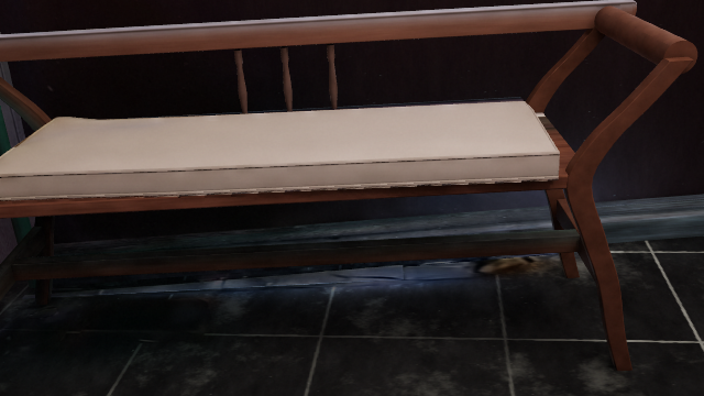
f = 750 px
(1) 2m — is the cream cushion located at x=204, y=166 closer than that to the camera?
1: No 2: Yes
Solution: 2
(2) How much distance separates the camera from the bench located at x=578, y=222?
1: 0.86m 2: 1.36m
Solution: 2
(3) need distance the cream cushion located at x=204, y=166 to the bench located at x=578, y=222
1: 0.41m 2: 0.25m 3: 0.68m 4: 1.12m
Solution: 3
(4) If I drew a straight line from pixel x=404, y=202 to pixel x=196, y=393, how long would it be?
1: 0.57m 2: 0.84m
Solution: 2
